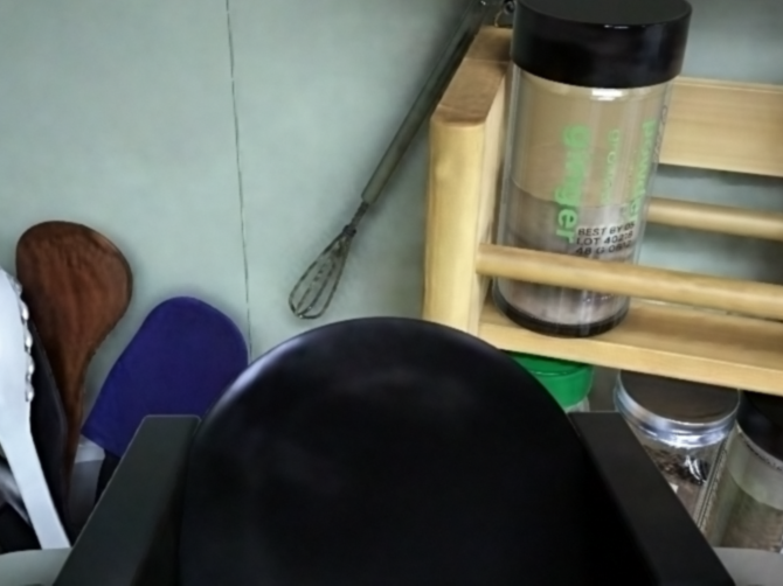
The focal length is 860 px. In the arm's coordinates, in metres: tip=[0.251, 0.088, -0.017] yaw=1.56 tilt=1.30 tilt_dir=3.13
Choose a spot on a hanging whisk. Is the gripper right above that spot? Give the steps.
Hanging whisk: at (418, 110)
Spot straight below the gripper: below the picture
Gap right in the picture ≈ 0.018 m
Gap up in the picture ≈ 0.220 m
Picture right, in the arm's axes = (cos(yaw), sin(yaw)) = (cos(1.56), sin(1.56)) = (0.011, 1.000)
Picture up, in the arm's axes = (-sin(yaw), cos(yaw)) = (-1.000, 0.011)
Move = gap right × picture right + gap up × picture up = 0.018 × (0.011, 1.000) + 0.220 × (-1.000, 0.011) = (-0.220, 0.020) m
Target = tip + move = (0.251, 0.088) + (-0.220, 0.020) = (0.031, 0.108) m
Distance to move = √((-0.220)² + 0.020²) = 0.221 m
Lined up (within 0.02 m)? 0.221 ≥ 0.02, so no
